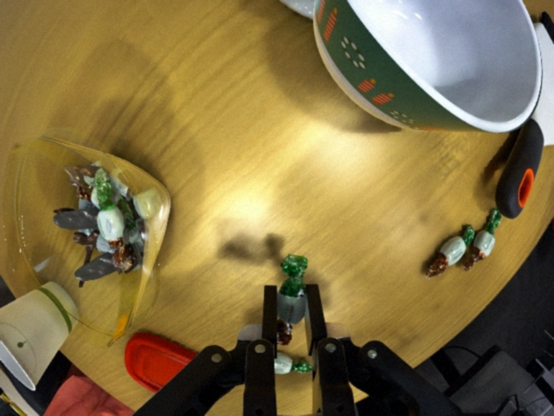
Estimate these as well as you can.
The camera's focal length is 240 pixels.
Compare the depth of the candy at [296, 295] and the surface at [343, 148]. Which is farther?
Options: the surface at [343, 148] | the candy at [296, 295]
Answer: the surface at [343, 148]
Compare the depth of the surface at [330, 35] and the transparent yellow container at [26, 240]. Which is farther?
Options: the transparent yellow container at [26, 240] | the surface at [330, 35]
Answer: the transparent yellow container at [26, 240]
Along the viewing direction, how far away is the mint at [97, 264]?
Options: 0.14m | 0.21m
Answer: 0.14m
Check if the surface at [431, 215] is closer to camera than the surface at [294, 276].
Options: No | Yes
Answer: No
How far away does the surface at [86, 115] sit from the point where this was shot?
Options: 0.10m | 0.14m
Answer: 0.14m
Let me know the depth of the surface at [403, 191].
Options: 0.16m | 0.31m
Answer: 0.16m
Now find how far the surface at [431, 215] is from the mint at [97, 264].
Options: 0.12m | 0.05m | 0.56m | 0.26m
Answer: 0.26m
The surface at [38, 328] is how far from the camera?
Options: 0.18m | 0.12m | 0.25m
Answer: 0.12m
